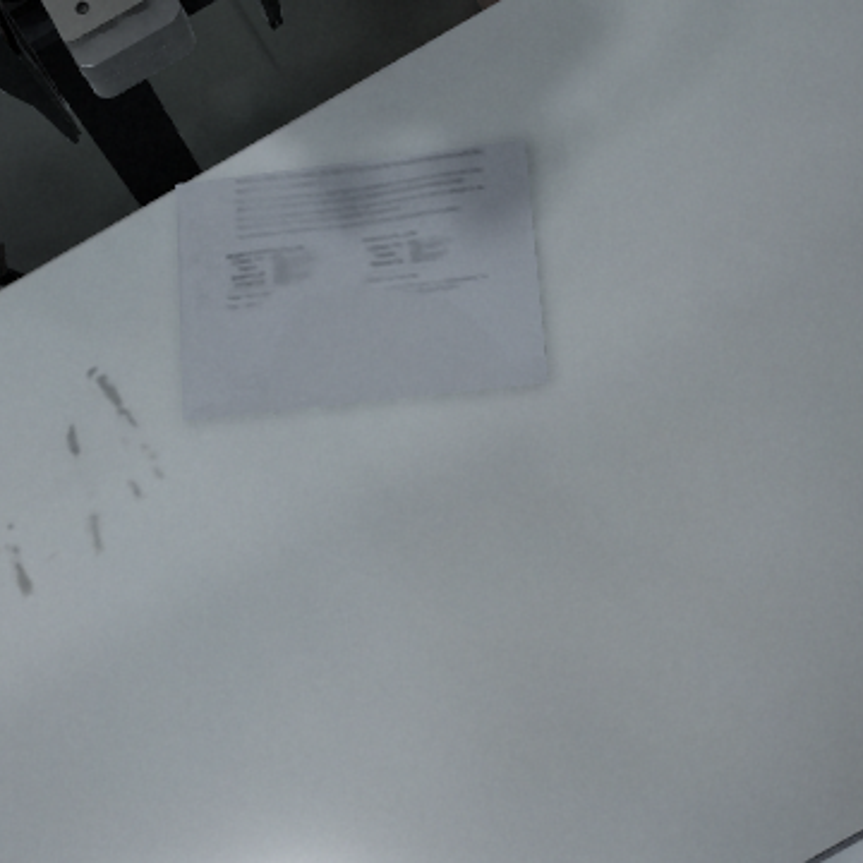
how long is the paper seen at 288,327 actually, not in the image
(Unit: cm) 20.9
